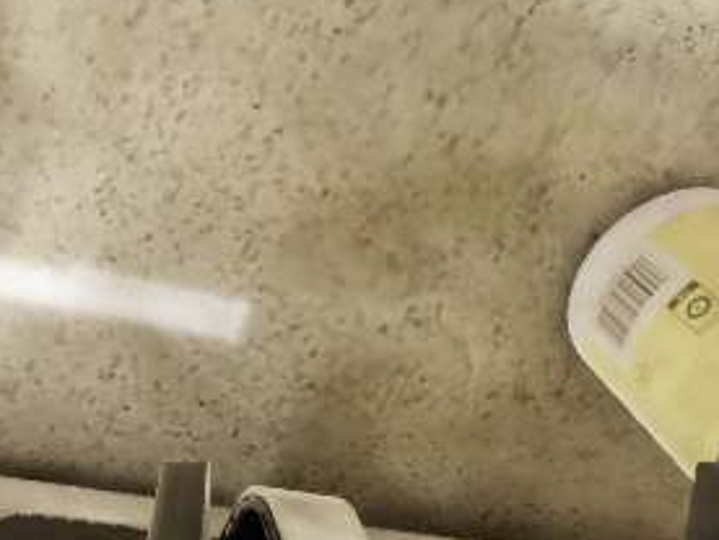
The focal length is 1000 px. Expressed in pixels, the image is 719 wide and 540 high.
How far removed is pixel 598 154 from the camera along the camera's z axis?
14.82 inches

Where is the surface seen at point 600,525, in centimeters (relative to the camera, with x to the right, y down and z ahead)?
(11.4, 12.3, 48.1)

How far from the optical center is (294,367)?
0.378 metres

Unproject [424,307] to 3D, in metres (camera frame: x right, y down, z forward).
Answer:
(0.024, 0.015, 0.384)

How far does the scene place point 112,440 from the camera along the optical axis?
367mm

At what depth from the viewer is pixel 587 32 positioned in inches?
13.83

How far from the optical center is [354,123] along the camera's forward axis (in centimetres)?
33.9

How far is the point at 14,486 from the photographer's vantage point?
1.062ft

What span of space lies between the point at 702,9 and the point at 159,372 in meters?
0.225

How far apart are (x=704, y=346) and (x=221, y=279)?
16.1 cm

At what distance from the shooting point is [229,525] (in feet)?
1.085

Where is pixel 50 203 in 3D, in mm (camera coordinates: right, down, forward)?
(-99, -21, 316)

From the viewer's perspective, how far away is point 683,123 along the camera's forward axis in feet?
1.253

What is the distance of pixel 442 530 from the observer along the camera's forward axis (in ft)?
1.472
